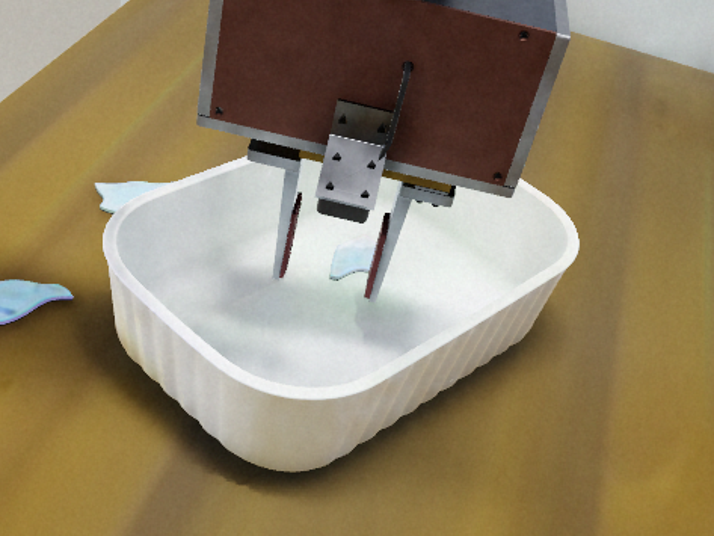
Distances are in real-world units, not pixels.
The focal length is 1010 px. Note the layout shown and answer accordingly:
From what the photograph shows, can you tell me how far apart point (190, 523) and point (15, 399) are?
0.356ft

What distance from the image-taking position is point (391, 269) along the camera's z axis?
60.9cm

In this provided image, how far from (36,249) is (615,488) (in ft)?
1.109

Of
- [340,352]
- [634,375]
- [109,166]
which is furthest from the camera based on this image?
[109,166]

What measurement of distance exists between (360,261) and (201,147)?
0.154 metres

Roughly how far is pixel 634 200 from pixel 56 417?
45.4cm

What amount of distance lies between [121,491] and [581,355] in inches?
11.03

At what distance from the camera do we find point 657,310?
0.641 m

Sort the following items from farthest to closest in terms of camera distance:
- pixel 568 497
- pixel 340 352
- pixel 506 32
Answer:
pixel 340 352
pixel 568 497
pixel 506 32

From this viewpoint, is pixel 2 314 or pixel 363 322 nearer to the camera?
pixel 2 314

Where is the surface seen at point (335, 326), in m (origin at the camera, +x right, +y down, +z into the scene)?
(-0.012, 0.033, 0.558)

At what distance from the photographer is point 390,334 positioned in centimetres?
56.2

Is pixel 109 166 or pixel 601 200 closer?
pixel 109 166

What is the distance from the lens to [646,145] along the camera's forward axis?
81.4 centimetres

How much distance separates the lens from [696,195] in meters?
0.767

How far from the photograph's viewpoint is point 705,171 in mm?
800

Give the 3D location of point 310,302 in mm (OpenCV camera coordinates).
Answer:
(-26, 20, 569)

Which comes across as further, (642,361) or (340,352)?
(642,361)

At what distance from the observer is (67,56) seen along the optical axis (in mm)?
742

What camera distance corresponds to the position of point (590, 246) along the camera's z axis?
683mm

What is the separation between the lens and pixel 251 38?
441 millimetres

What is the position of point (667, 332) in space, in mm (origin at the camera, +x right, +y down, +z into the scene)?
(190, 40, 624)

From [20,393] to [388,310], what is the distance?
0.684 feet
